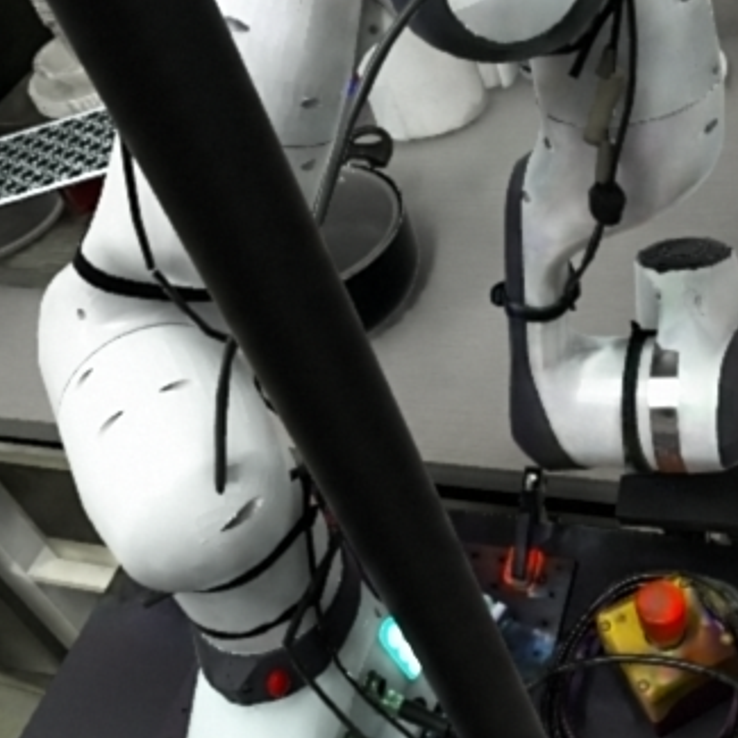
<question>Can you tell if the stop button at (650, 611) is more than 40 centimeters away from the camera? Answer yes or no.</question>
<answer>yes</answer>
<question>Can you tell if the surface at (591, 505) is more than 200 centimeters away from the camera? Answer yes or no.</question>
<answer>no</answer>
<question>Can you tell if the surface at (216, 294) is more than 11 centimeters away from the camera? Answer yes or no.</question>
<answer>yes</answer>
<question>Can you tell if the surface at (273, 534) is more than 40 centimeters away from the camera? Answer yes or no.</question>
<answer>yes</answer>
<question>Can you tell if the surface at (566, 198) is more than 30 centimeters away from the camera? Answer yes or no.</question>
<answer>yes</answer>
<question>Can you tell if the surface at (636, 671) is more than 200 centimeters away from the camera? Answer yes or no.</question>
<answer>no</answer>
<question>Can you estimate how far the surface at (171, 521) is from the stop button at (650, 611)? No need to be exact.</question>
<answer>around 38 centimeters</answer>
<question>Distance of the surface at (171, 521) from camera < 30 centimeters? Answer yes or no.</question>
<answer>no</answer>
